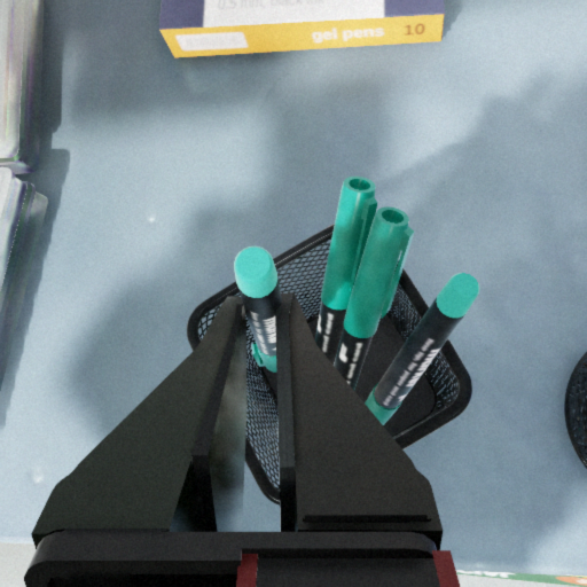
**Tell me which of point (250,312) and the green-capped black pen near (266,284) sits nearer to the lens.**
The green-capped black pen near (266,284)

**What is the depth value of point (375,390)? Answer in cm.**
~23 cm

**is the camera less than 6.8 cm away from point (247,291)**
No

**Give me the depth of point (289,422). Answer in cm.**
~11 cm

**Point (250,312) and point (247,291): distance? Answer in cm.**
~2 cm

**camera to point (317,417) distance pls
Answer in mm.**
~112 mm

